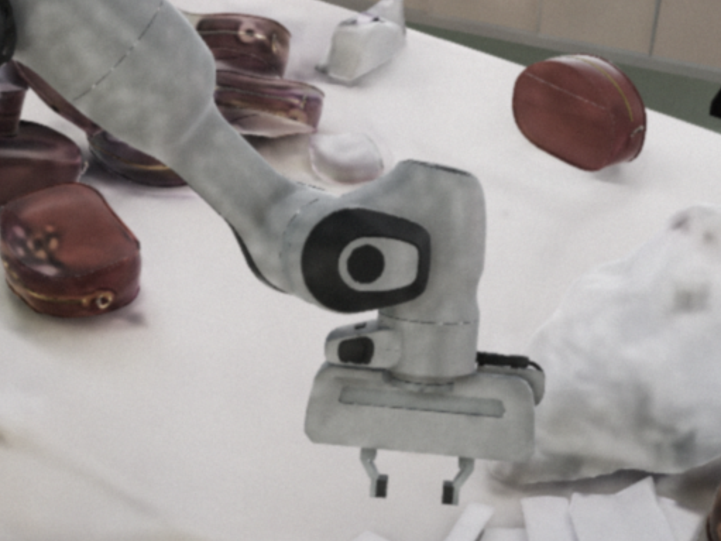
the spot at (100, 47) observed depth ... 1.04 m.
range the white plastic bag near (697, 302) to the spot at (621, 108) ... 0.63 m.
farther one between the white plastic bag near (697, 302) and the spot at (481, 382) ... The white plastic bag near (697, 302).
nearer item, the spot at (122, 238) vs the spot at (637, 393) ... The spot at (637, 393).
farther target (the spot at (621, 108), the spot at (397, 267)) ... The spot at (621, 108).
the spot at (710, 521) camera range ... 1.50 m.
